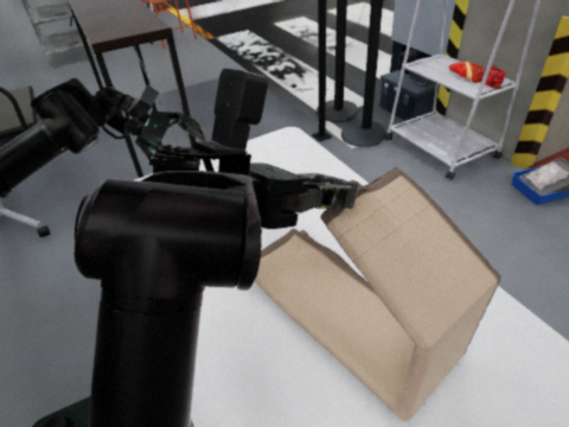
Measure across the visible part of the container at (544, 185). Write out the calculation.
Real span ≈ 19.3 cm
Edge pixels: (544, 165), (555, 200)
Span in pixels = sqrt((555 - 544)^2 + (200 - 165)^2) = 37 px
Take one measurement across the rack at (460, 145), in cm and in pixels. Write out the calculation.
Real span ≈ 61.8 cm
Edge pixels: (401, 66), (515, 95)
Span in pixels = sqrt((515 - 401)^2 + (95 - 66)^2) = 118 px
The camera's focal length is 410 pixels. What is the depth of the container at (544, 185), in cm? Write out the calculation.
Depth = focal length * real span / span in pixels = 410 * 19.3 / 37 = 213.9 cm
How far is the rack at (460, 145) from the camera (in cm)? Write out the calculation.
Depth = focal length * real span / span in pixels = 410 * 61.8 / 118 = 214.7 cm
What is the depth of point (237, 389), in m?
0.668
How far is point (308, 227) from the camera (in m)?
0.943
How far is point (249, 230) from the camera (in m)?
0.288
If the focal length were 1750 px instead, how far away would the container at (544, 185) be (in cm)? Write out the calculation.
Depth = focal length * real span / span in pixels = 1750 * 19.3 / 37 = 912.8 cm
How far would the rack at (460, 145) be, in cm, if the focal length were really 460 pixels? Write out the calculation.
Depth = focal length * real span / span in pixels = 460 * 61.8 / 118 = 240.9 cm
